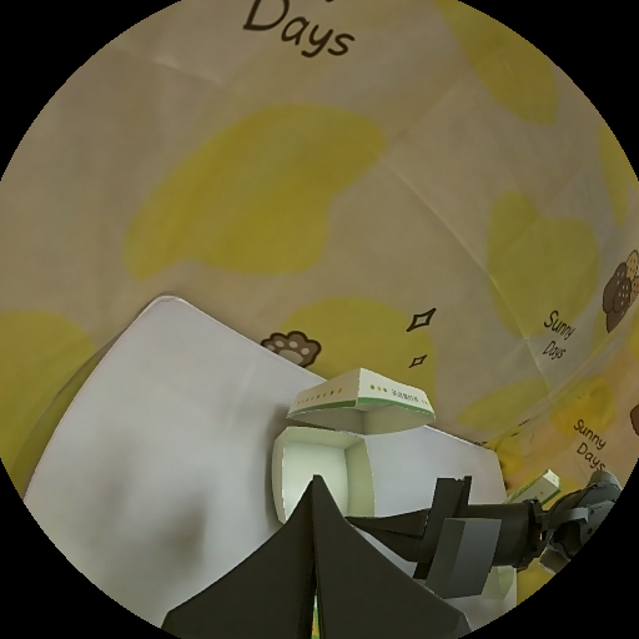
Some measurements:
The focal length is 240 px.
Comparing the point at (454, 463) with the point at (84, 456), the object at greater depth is the point at (454, 463).
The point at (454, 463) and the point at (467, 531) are 48.5 centimeters apart.
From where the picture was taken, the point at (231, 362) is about 29.0 centimeters away.
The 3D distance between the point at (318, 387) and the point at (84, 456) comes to 24.2 centimeters.
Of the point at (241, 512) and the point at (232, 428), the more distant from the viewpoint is the point at (232, 428).
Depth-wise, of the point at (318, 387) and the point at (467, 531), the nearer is the point at (467, 531).
